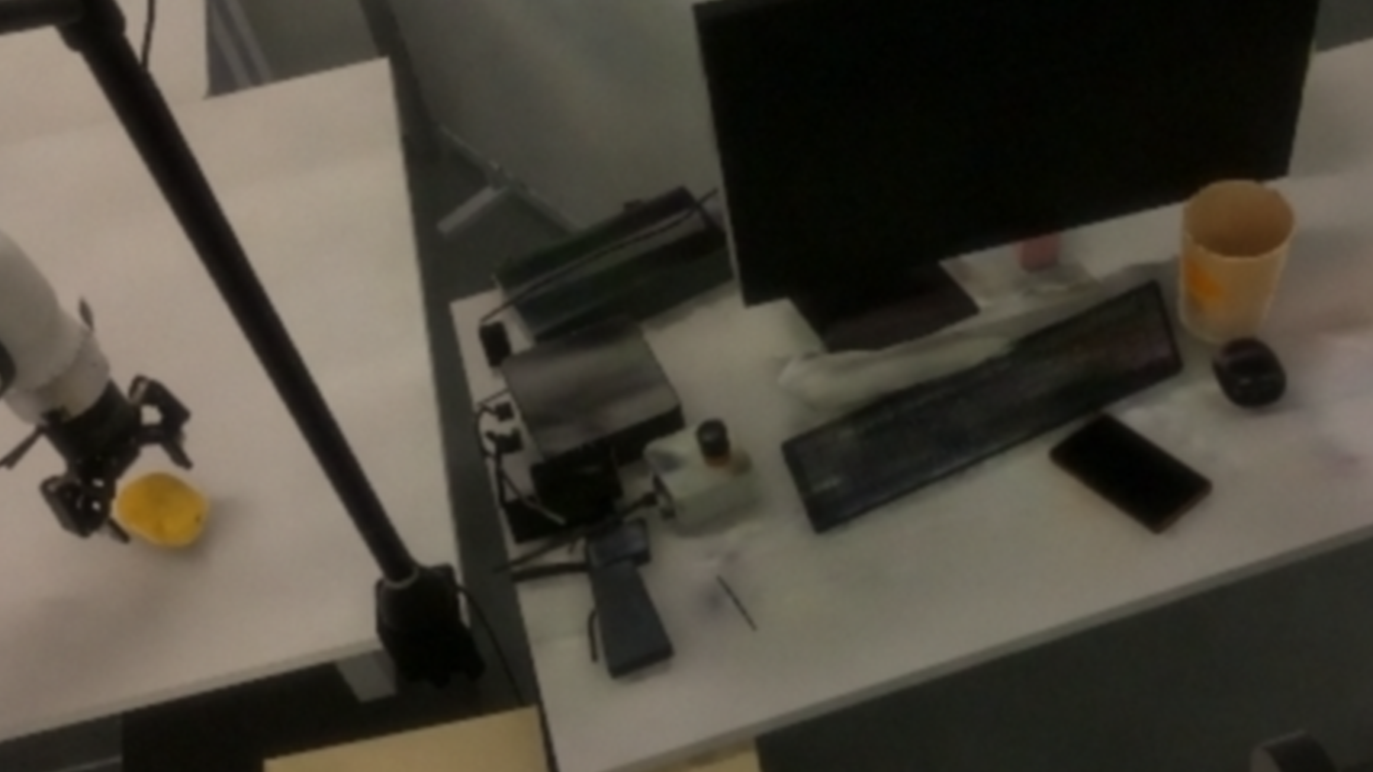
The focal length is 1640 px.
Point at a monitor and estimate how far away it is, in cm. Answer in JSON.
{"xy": [937, 62], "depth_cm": 137.9}
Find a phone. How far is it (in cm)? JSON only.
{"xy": [1152, 503], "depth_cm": 152.1}
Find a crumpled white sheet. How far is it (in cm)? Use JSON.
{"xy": [882, 374], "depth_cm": 161.7}
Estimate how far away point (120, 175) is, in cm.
186.2
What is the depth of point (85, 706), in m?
1.490
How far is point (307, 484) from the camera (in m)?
1.600
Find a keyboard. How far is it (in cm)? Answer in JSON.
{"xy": [879, 435], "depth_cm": 158.9}
